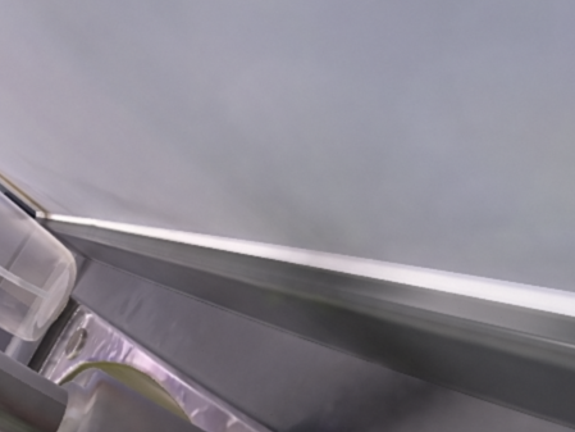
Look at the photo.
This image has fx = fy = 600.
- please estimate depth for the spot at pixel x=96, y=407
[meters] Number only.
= 0.174
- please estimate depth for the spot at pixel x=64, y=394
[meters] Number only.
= 0.181
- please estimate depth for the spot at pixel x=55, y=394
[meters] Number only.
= 0.177
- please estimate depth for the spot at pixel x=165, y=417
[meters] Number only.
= 0.195
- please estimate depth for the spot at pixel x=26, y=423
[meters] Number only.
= 0.167
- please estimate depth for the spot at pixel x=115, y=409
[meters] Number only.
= 0.178
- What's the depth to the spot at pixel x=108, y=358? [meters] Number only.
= 0.480
